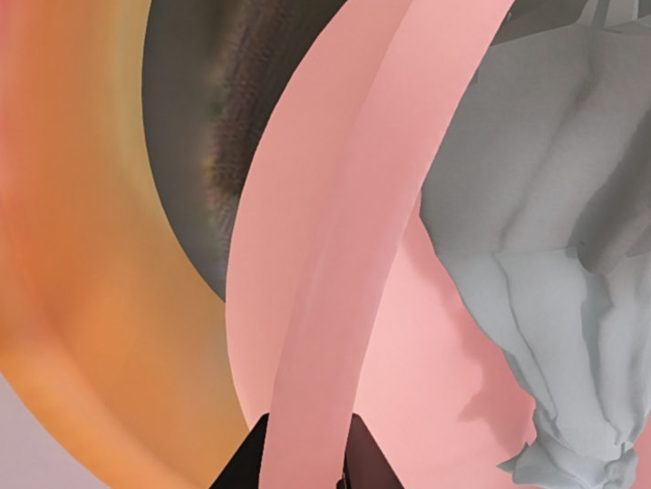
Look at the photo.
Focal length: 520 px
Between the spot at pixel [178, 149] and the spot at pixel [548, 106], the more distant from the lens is the spot at pixel [178, 149].
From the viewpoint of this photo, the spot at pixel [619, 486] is 19.1 cm away.
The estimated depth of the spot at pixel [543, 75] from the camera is 10.2 cm.
